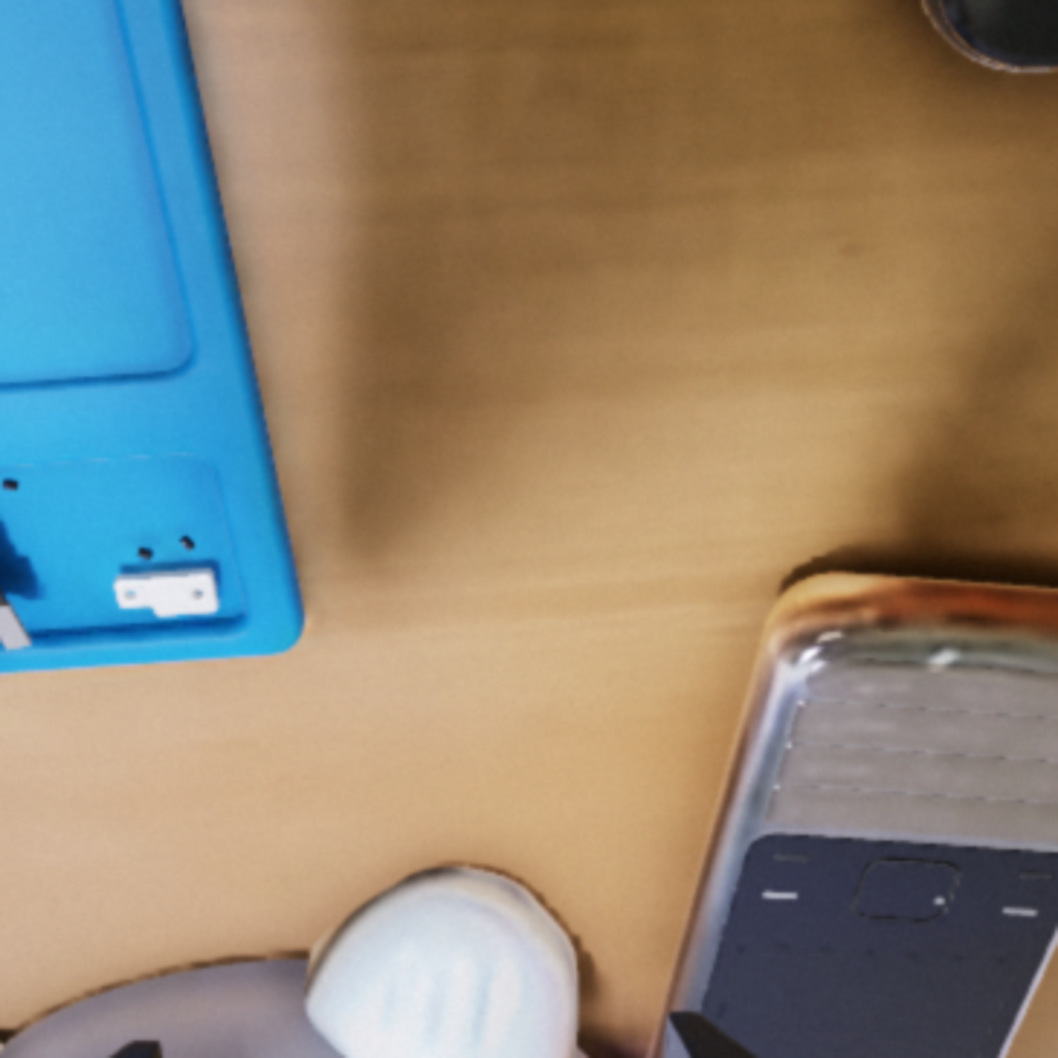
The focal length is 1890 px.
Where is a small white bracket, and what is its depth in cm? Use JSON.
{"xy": [169, 601], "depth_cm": 20.9}
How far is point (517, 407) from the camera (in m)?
0.197
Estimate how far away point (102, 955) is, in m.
0.252
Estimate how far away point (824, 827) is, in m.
0.218
